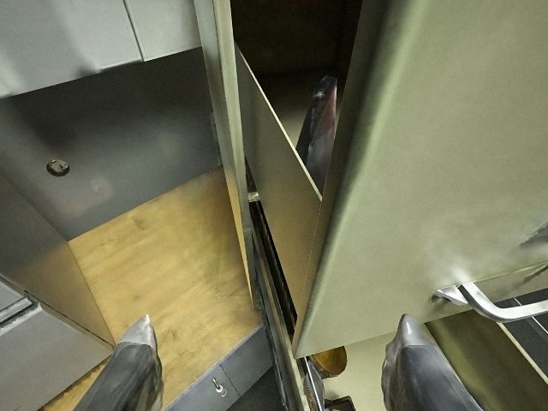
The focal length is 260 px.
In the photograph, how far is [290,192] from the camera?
203 millimetres

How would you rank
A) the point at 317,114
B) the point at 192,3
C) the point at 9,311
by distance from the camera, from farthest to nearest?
the point at 192,3, the point at 9,311, the point at 317,114

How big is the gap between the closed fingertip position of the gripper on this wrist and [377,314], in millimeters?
150

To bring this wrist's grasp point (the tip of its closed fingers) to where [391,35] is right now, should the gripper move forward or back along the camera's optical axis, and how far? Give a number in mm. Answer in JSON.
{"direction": "back", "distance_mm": 33}

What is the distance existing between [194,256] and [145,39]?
66.8 cm

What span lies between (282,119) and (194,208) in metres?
0.575

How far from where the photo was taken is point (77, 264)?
0.798 metres

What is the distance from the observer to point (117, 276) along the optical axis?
30.74 inches

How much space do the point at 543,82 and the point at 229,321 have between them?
742mm

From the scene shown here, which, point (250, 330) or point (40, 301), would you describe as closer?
point (40, 301)

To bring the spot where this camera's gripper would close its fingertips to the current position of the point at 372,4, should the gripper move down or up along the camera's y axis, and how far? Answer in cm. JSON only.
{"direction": "up", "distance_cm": 8.0}

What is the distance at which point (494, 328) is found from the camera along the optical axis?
0.417 metres

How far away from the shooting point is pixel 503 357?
0.412 meters

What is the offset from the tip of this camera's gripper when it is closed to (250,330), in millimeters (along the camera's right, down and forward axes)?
(-64, 291, 600)

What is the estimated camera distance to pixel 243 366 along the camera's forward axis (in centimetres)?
93.0

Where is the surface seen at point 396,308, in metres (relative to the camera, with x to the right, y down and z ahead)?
(0.094, 0.080, 0.205)

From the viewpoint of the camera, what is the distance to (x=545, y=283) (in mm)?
285

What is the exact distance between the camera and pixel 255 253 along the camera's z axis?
0.631 m

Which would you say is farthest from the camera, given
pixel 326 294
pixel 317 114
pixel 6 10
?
pixel 6 10

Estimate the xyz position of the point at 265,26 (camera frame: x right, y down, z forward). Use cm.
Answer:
(-2.4, -42.3, 61.3)

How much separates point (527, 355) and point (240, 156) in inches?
19.24

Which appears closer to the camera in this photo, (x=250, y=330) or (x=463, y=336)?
(x=463, y=336)

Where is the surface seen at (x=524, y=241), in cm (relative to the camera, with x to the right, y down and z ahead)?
(15.3, 2.2, 16.6)

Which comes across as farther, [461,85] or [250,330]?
[250,330]

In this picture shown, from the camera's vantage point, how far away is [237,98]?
0.283 metres

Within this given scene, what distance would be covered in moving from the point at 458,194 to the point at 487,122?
0.111 ft
